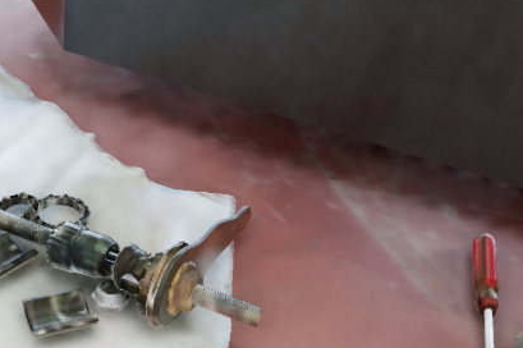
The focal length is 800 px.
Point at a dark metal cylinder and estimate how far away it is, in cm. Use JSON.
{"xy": [87, 247], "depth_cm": 37.5}
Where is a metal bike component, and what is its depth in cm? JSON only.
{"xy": [174, 287], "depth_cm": 35.6}
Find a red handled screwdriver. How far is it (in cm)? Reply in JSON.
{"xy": [487, 307], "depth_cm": 40.5}
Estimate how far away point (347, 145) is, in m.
0.525
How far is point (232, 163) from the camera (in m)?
0.492
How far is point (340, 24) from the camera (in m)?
0.429
